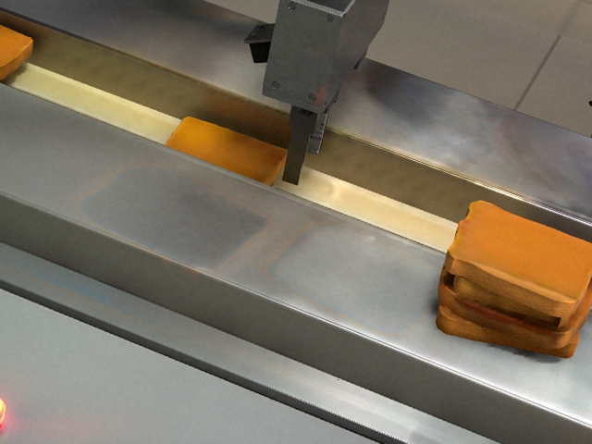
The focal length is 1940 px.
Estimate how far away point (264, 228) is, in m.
1.280
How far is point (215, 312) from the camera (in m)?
1.239
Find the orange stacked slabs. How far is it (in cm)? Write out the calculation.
Position in the image: (561, 261)
Opposite edges: (455, 233), (588, 286)
Size in the image = √((588 - 455)² + (286 - 233)²) = 143 px
Real size ≈ 8.9 cm
Depth = focal length × real size / size in the image = 1940 × 8.9 / 143 = 120.7 cm
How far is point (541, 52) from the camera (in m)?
3.242
